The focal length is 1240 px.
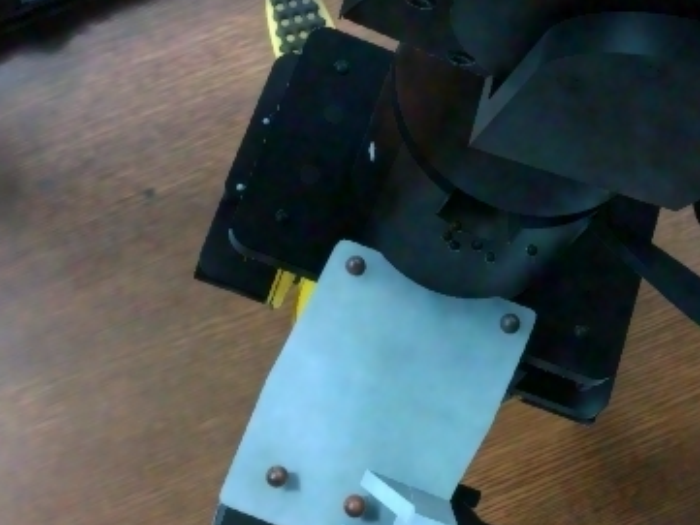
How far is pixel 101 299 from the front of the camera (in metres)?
0.519

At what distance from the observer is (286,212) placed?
30.4 centimetres

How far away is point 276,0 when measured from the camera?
0.415 m

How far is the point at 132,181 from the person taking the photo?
52.9 centimetres

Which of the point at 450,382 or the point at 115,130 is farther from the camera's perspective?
the point at 115,130

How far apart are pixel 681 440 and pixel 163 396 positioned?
0.709 feet

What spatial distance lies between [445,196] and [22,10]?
0.327 metres

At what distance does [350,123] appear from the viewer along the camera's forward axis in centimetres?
31.6

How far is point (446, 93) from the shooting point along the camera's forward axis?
22.9 cm

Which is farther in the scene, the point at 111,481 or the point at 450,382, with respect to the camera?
the point at 111,481

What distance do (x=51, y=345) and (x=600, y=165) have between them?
370 millimetres

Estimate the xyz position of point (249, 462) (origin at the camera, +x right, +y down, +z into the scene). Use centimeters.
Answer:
(-2.4, 4.7, 28.8)

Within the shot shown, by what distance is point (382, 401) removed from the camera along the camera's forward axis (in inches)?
11.29

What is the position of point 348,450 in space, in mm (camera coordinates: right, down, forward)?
(0, 44, 287)

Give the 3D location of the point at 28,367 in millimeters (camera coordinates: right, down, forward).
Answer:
(-133, 43, 513)

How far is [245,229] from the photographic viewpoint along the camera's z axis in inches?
11.86

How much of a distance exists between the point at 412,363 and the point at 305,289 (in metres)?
0.104

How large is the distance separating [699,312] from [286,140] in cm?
11.0

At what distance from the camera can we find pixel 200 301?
0.519 metres

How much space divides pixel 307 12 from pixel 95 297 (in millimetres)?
170
